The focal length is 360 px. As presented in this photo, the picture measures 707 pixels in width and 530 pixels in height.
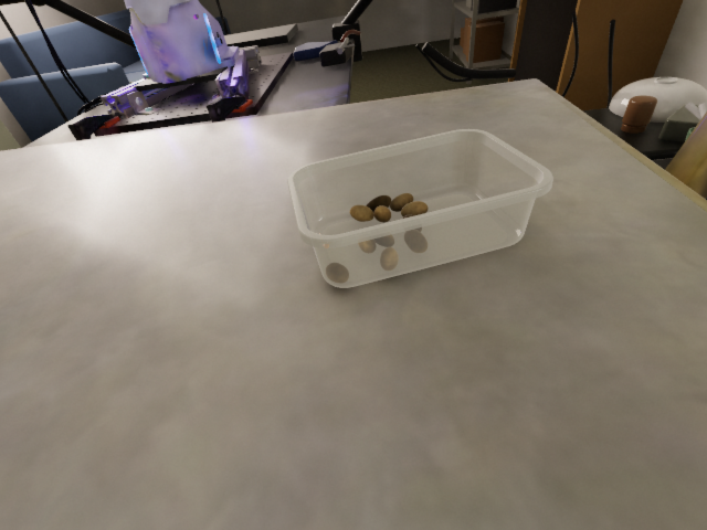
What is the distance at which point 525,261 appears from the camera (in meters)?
0.232

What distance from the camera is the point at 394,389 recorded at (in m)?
0.175

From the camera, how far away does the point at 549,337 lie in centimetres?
18.8

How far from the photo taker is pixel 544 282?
0.217 metres

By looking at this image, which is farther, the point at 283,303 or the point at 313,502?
the point at 283,303

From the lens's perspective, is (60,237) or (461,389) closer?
(461,389)

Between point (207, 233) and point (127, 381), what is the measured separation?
14.1 cm

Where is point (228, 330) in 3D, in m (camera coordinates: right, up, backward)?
(-0.077, -0.040, -0.216)

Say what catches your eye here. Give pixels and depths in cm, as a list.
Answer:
- translucent container (441, 168): 29.2 cm

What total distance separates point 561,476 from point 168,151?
0.514m

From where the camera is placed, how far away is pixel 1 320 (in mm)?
247

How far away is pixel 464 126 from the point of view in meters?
0.406

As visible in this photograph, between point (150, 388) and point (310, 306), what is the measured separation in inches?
3.87

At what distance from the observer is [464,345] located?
190 mm

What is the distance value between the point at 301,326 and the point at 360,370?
47 millimetres

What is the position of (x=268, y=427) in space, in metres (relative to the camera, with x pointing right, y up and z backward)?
(-0.040, -0.076, -0.167)

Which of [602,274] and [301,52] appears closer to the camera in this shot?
[602,274]

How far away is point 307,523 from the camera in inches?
5.39
